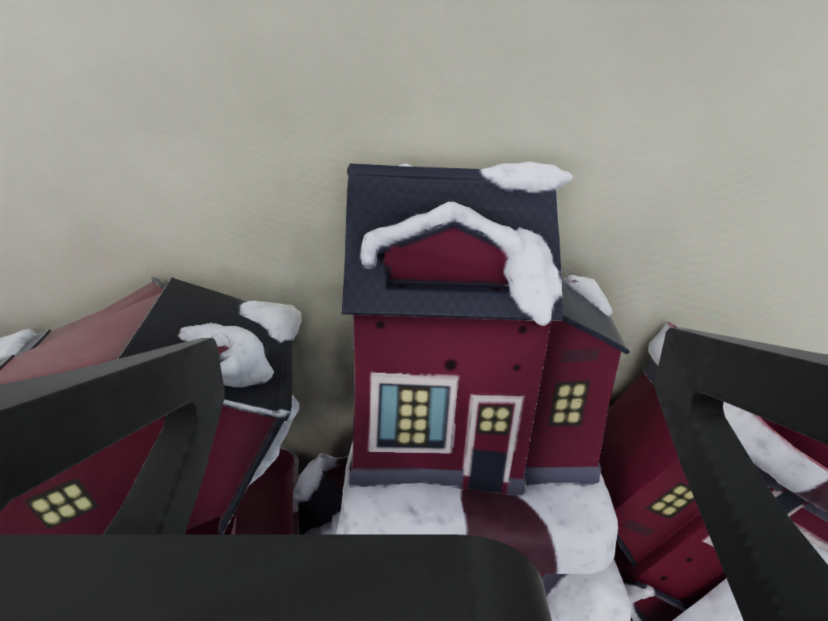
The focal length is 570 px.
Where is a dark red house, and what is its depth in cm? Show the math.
Pixel: (437, 448)
Edges: (354, 363), (616, 369)
Size in pixels = √((616 - 354)² + (369 - 363)²) = 262 px
Actual size ≈ 7.9 cm
Depth = focal length · actual size / size in pixels = 570 · 7.9 / 262 = 17.2 cm
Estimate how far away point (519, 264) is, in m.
0.16
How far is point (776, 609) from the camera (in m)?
0.08
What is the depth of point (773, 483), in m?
0.18
